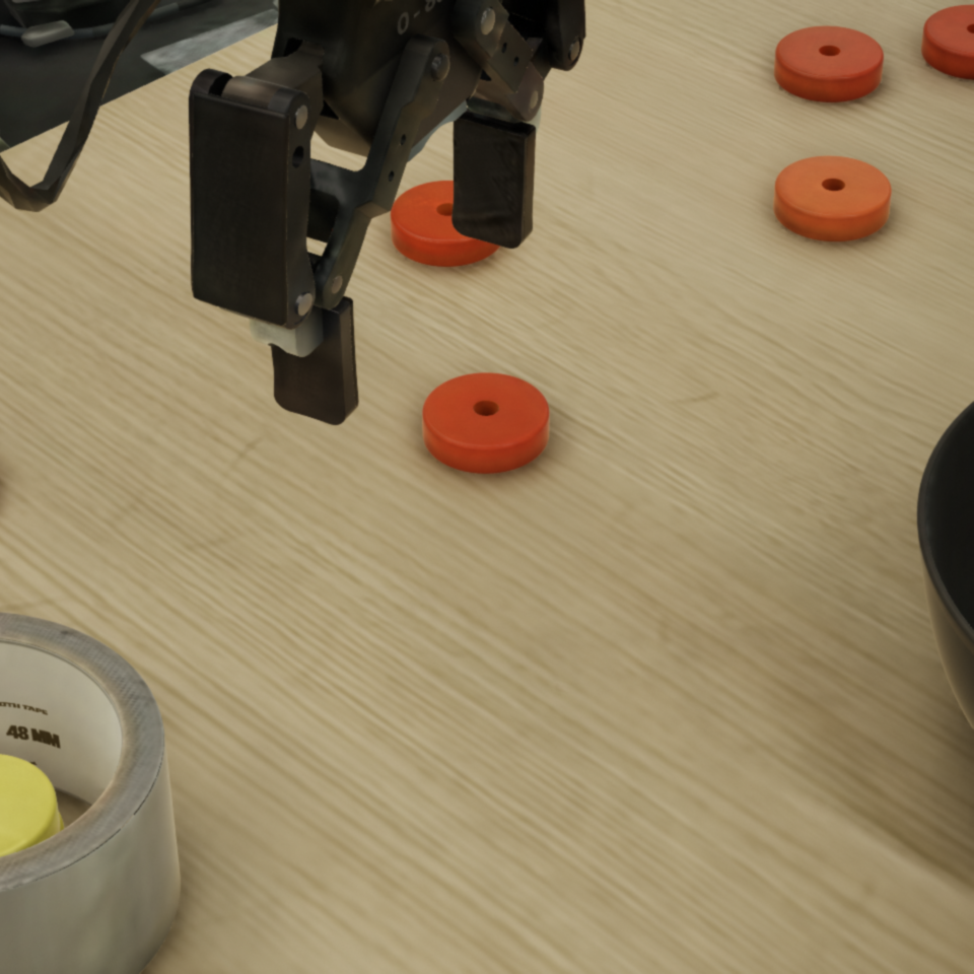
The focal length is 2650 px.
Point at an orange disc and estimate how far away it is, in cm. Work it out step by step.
Position in the image: (501, 422)
Edges: (422, 423), (549, 423)
Apparent size = 549 - 422 = 127 px
True size ≈ 3.7 cm
Distance = focal length * true size / apparent size = 2650 * 3.7 / 127 = 77.2 cm
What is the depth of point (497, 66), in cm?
66.5
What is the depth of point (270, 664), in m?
0.698
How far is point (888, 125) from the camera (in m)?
0.895
